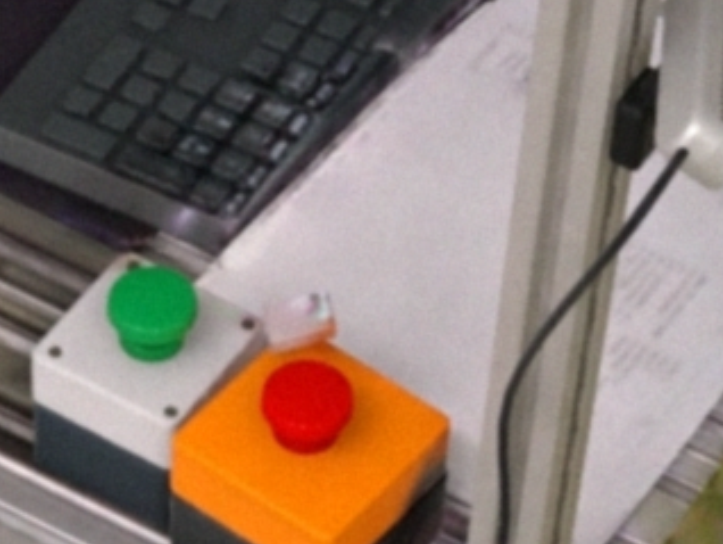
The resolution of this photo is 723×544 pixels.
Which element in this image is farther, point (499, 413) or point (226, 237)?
point (226, 237)

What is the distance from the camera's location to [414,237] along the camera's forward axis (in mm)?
1847

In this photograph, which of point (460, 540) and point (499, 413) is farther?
point (460, 540)

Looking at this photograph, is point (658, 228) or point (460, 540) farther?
point (658, 228)

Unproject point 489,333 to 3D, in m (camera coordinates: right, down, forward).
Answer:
(0.055, 0.026, 1.812)

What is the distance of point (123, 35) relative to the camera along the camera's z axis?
1.900m

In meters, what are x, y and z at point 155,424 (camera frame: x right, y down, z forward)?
(-0.083, 0.061, 1.690)

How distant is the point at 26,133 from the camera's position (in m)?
1.861

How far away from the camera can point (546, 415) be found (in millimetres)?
1552

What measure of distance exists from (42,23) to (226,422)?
314 millimetres

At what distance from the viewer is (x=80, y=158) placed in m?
1.852

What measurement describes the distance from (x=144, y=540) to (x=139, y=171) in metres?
0.190

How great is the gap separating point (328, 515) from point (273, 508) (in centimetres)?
2.2

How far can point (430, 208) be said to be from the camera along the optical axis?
1.860 m

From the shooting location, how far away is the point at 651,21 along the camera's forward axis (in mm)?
1425

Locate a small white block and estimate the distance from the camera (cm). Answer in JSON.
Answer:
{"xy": [312, 326], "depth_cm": 171.0}

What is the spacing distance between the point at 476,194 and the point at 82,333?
23.1cm

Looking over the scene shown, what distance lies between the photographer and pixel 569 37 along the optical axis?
56.12 inches
